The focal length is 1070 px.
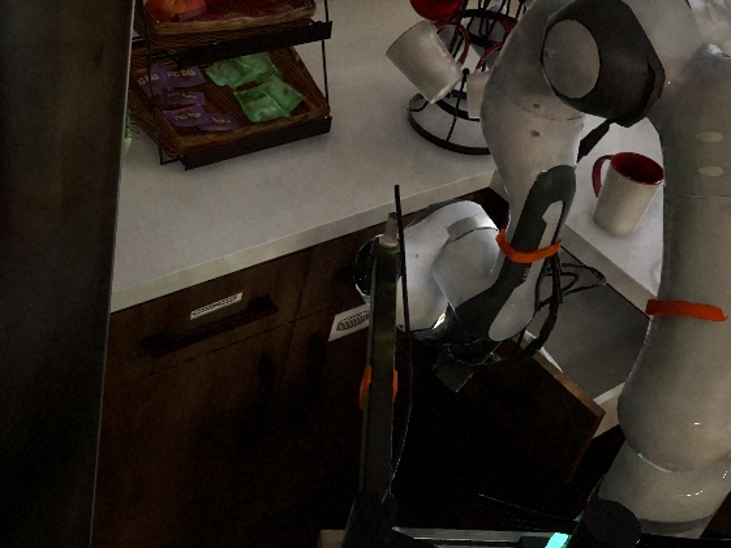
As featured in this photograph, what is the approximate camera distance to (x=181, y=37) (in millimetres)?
1571

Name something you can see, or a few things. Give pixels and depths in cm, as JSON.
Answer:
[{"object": "drawer", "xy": [241, 313], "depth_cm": 160.5}, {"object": "black mug tree", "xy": [477, 41], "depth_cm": 174.3}]

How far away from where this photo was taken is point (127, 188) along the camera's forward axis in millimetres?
1563

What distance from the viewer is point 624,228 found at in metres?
1.730

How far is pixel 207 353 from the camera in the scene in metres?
1.616

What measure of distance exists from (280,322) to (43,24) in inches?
38.01

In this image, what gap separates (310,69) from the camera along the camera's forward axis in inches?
76.62

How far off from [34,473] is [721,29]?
78.7 cm

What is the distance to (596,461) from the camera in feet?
5.867

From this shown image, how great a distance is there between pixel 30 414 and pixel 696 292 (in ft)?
2.058

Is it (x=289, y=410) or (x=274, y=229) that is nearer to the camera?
(x=274, y=229)

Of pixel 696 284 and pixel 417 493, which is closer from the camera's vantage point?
pixel 696 284

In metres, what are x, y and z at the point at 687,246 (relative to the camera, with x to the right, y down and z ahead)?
(0.280, -0.024, 0.934)

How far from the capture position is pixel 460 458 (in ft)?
6.950

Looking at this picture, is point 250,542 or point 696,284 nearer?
point 696,284

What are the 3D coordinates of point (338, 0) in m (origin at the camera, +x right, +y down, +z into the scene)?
(-0.056, -0.561, 2.189)

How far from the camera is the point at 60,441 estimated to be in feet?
3.553

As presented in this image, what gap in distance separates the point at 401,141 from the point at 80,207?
0.984 m
